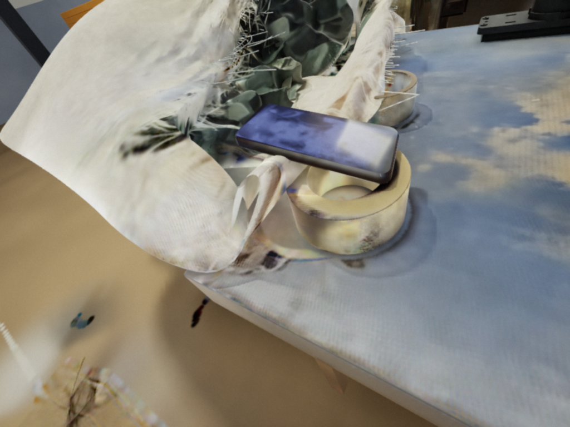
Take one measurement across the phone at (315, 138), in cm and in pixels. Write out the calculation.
True span: about 15.1 cm
Edge pixels: (246, 121), (395, 158)
Span in the image = sqrt((395 - 246)^2 + (158 - 121)^2) = 154 px
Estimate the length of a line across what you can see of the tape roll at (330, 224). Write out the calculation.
True span: about 9.7 cm
Edge pixels: (294, 216), (408, 195)
Span in the image = sqrt((408 - 294)^2 + (216 - 195)^2) = 116 px
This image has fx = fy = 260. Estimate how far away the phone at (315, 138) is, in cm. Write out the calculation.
Distance from the camera = focal length * true span / span in the image = 260 * 15.1 / 154 = 25.5 cm
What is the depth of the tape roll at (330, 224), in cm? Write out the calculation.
Distance from the camera = focal length * true span / span in the image = 260 * 9.7 / 116 = 21.7 cm
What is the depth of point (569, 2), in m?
0.390
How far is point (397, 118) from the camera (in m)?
0.347
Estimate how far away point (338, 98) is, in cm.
31.5
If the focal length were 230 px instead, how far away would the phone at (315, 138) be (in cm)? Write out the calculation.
Distance from the camera = focal length * true span / span in the image = 230 * 15.1 / 154 = 22.6 cm
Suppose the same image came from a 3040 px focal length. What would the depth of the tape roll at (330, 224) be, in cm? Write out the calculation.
Distance from the camera = focal length * true span / span in the image = 3040 * 9.7 / 116 = 254.2 cm
